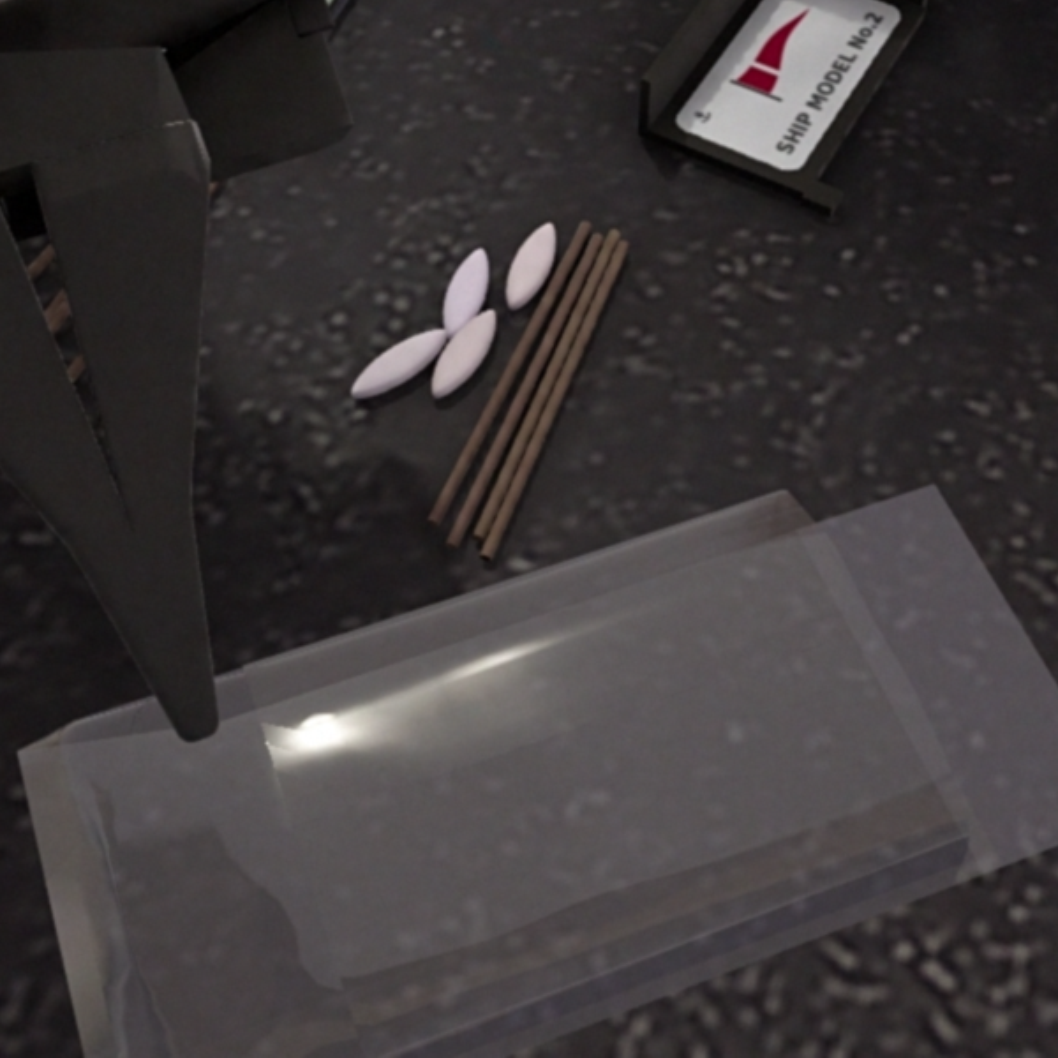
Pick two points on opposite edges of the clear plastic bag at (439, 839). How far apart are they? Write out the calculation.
Physical size ≈ 15.1 cm
Edges: (63, 962), (1033, 646)
Apparent size = √((1033 − 63)² + (962 − 646)²) = 1020 px
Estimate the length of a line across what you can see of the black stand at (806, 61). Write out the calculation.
Physical size ≈ 3.9 cm
Edges: (694, 10), (874, 92)
Apparent size = √((874 − 694)² + (92 − 10)²) = 198 px
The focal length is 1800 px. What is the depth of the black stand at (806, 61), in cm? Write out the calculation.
Distance = focal length × physical size / apparent size = 1800 × 3.9 / 198 = 35.5 cm
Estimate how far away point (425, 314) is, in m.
0.32
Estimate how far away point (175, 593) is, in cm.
22.8
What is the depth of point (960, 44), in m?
0.36
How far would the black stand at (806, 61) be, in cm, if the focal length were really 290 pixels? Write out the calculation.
Distance = focal length × physical size / apparent size = 290 × 3.9 / 198 = 5.7 cm
